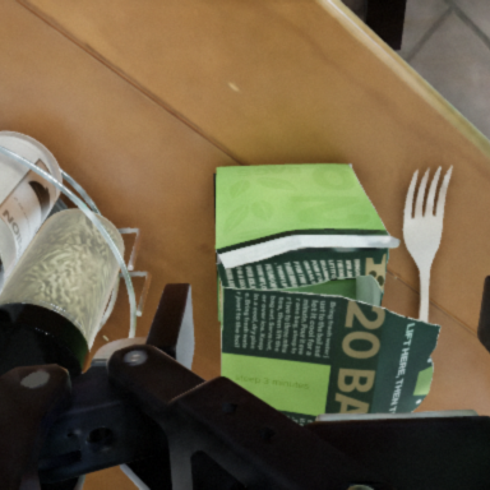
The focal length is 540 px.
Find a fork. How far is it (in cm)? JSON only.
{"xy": [426, 240], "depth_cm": 29.6}
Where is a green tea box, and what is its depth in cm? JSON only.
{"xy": [310, 231], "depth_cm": 19.9}
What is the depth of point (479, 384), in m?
0.357
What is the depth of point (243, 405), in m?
0.089
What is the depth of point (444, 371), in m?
0.350
